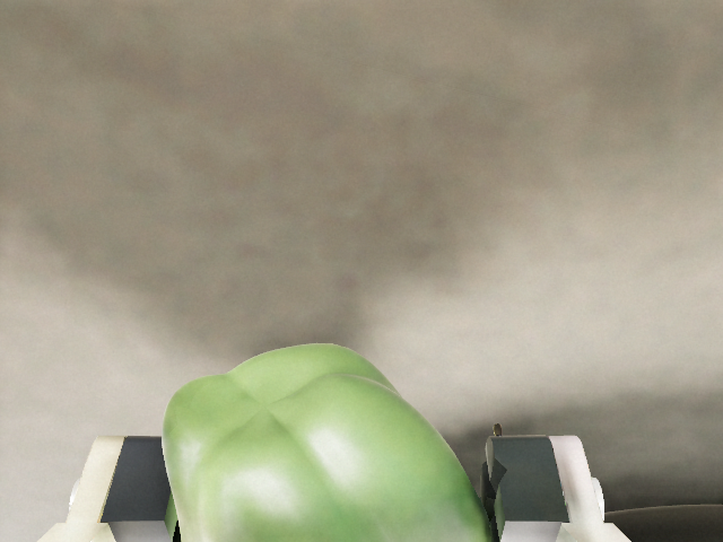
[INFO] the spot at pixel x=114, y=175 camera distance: 5 inches
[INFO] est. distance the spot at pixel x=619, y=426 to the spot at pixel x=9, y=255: 5 inches
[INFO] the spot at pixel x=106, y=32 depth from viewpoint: 4 inches
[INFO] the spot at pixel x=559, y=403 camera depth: 7 inches
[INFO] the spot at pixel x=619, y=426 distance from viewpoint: 7 inches
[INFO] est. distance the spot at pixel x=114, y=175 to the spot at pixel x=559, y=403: 4 inches
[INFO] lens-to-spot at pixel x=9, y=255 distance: 5 inches
